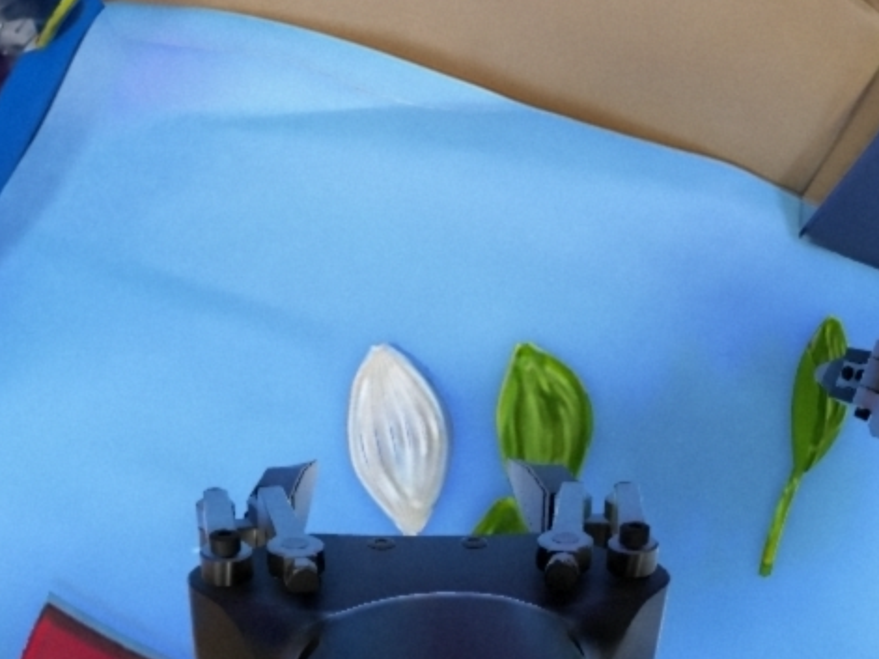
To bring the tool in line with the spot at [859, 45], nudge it right.
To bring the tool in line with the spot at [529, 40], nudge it right.
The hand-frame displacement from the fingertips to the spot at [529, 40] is 5.9 cm to the right, 18.1 cm up and 6.7 cm forward.
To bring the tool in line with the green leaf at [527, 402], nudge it right.
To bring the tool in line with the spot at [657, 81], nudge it right.
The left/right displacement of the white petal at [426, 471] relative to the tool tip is 0.7 cm to the right.
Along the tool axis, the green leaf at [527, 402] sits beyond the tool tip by 4.2 cm.
